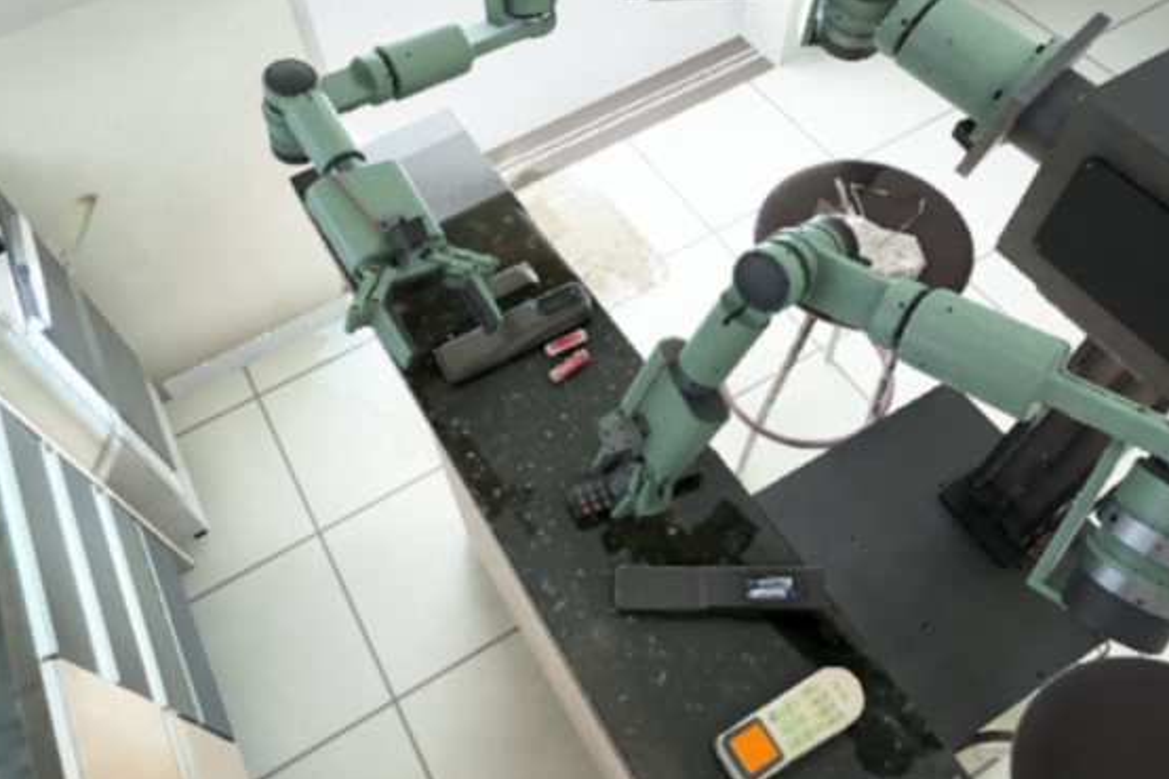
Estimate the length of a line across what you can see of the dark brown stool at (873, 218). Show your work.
True size ≈ 37.4 cm
Edges: (769, 191), (972, 244)
Size in pixels = sqrt((972 - 769)^2 + (244 - 191)^2) = 210 px
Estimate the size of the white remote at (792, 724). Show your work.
True size ≈ 14.7 cm
Edges: (727, 767), (859, 681)
Size in pixels = sqrt((859 - 727)^2 + (767 - 681)^2) = 158 px
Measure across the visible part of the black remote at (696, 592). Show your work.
True size ≈ 20.9 cm
Edges: (615, 592), (827, 592)
Size in pixels = 827 - 615 = 212 px
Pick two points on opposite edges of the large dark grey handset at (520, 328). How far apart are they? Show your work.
True size ≈ 19.8 cm
Edges: (442, 368), (587, 296)
Size in pixels = sqrt((587 - 442)^2 + (368 - 296)^2) = 162 px
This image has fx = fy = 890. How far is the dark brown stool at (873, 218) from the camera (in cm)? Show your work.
Distance from the camera = focal length * true size / size in pixels = 890 * 37.4 / 210 = 158.5 cm
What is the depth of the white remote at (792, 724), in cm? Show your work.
Distance from the camera = focal length * true size / size in pixels = 890 * 14.7 / 158 = 82.8 cm
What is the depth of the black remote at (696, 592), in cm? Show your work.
Distance from the camera = focal length * true size / size in pixels = 890 * 20.9 / 212 = 87.7 cm
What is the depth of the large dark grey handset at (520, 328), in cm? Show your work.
Distance from the camera = focal length * true size / size in pixels = 890 * 19.8 / 162 = 108.8 cm
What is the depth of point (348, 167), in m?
0.831
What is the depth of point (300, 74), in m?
0.885
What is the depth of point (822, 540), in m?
1.685
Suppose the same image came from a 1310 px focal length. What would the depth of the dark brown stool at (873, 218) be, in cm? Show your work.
Distance from the camera = focal length * true size / size in pixels = 1310 * 37.4 / 210 = 233.3 cm
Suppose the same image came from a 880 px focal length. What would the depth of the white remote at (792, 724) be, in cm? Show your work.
Distance from the camera = focal length * true size / size in pixels = 880 * 14.7 / 158 = 81.9 cm
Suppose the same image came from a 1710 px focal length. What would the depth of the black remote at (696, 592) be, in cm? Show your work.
Distance from the camera = focal length * true size / size in pixels = 1710 * 20.9 / 212 = 168.6 cm
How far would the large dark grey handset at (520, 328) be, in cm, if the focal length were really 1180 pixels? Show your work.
Distance from the camera = focal length * true size / size in pixels = 1180 * 19.8 / 162 = 144.2 cm
